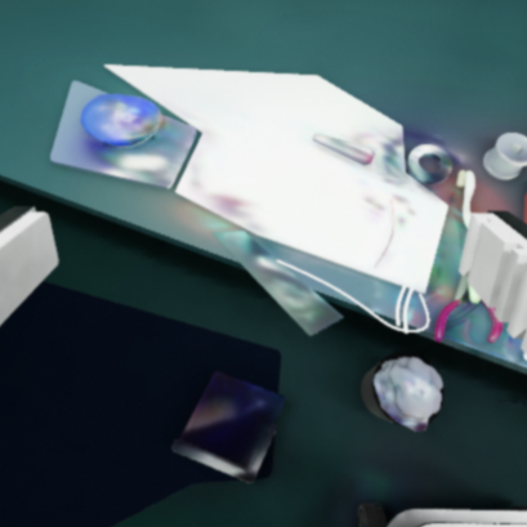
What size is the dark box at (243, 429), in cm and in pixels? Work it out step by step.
Physical size ≈ 21.1 cm
Edges: (194, 409), (270, 441)
Size in the image = √((270 − 194)² + (441 − 409)²) = 82 px
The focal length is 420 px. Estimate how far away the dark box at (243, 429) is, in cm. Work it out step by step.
Distance from the camera = focal length × physical size ÷ size in the image = 420 × 21.1 ÷ 82 = 108.1 cm
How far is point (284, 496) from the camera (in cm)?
109.7
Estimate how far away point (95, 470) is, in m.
1.118
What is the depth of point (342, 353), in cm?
124.2
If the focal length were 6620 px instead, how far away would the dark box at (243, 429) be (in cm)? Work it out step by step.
Distance from the camera = focal length × physical size ÷ size in the image = 6620 × 21.1 ÷ 82 = 1703.4 cm
